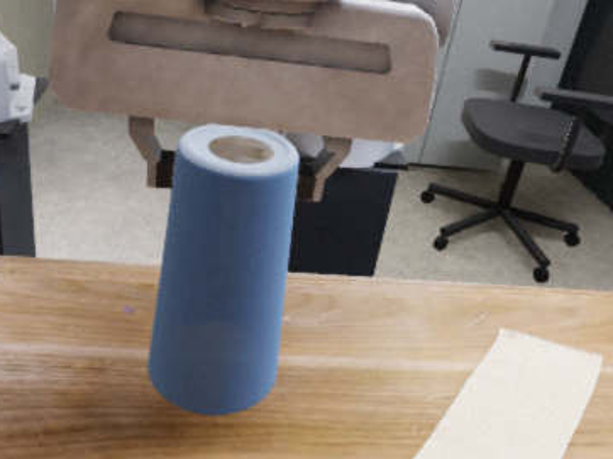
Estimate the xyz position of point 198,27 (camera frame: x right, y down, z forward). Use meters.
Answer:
(-0.053, -0.100, 0.293)

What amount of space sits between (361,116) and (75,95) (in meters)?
0.148

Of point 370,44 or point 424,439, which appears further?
point 424,439

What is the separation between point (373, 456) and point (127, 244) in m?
1.767

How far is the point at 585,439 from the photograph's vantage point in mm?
459

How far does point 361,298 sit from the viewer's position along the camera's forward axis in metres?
0.557

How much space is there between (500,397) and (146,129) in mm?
330

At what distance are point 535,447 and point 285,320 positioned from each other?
0.672 ft

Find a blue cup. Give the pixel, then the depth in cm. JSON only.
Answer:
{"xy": [207, 346], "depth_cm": 37.3}

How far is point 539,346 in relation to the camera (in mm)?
535

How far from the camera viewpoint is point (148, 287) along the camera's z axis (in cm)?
52.5

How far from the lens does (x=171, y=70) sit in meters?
0.300

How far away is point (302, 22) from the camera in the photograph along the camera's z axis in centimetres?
29.0

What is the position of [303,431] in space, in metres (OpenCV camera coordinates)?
(-0.002, 0.134, 0.425)

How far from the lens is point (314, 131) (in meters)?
0.327

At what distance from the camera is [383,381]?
0.475 metres
